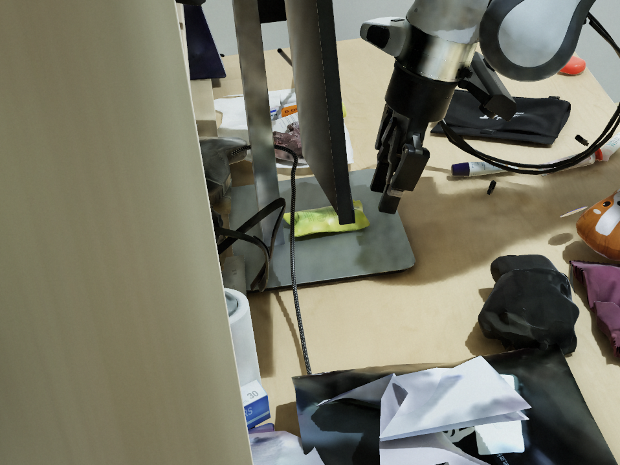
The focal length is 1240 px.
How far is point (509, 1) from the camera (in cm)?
125.7
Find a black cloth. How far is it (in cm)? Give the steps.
Pixel: (521, 321)
Endpoints: (487, 298), (578, 307)
Apparent size = √((578 - 487)² + (307 - 298)²) = 91 px
Physical size ≈ 9.4 cm
Depth = focal length · physical size / apparent size = 1240 · 9.4 / 91 = 128.1 cm
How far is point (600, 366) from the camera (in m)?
1.253
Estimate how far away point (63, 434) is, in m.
0.860
